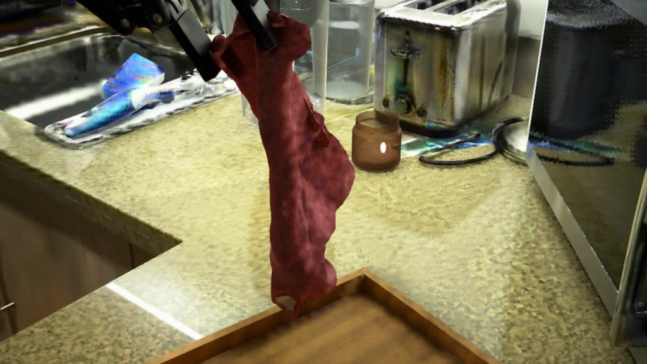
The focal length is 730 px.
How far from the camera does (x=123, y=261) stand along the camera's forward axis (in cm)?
93.6

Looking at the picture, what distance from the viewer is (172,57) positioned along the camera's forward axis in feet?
4.95

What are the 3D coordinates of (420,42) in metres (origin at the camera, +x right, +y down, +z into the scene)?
(0.127, -0.184, 0.965)

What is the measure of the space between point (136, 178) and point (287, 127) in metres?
0.52

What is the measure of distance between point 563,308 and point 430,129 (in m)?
0.39

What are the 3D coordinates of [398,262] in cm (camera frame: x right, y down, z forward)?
(7.6, 8.2, 74.6)

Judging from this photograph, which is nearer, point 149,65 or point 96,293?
point 96,293

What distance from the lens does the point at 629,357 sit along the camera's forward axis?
61.9 cm

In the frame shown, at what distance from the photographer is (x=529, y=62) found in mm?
1138

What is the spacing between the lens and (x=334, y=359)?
60.4 centimetres

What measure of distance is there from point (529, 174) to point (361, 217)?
24.1 cm

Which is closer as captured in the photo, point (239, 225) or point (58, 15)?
point (239, 225)

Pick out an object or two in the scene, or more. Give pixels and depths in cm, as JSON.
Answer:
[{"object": "wooden tray wall", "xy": [206, 349], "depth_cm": 59.9}, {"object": "brown glass candle", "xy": [371, 143], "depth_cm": 90.6}, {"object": "power cord", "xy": [433, 162], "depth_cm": 93.7}]

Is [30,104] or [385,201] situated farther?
[30,104]

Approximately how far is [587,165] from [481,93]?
37.1cm

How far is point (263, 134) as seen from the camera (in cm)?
42.7

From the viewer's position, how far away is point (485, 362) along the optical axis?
0.58 meters

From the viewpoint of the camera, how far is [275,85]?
1.346ft
